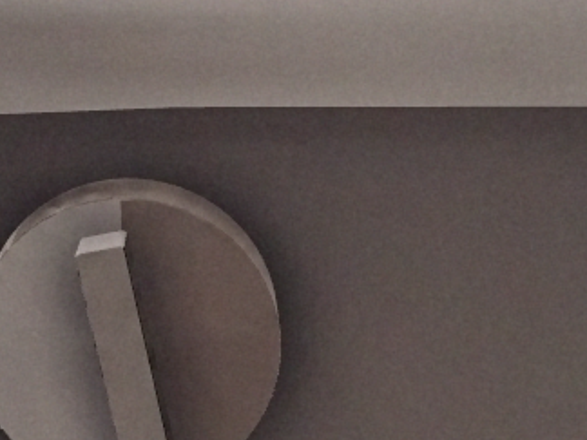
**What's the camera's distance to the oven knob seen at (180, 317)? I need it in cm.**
Roughly 21.8 centimeters.

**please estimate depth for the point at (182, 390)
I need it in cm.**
Roughly 22.0 centimeters.

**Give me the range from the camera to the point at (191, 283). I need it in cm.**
Roughly 21.7 centimeters.

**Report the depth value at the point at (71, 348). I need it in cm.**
Roughly 21.8 centimeters.

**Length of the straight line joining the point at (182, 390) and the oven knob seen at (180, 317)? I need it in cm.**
Roughly 1.0 centimeters.

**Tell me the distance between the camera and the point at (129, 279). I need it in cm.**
Roughly 20.8 centimeters.

